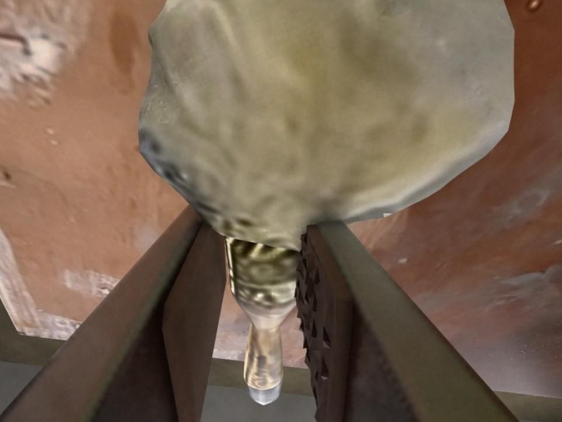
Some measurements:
Say the depth of the surface at (168,394). Give it in cm. Just the number. Answer: 4.1
How far away does the surface at (254,237) sit from the point where this was shot, in cm? Just the number. Answer: 6.4
What's the distance to the surface at (119,301) from the camera position, in cm? Just the number. Answer: 3.5
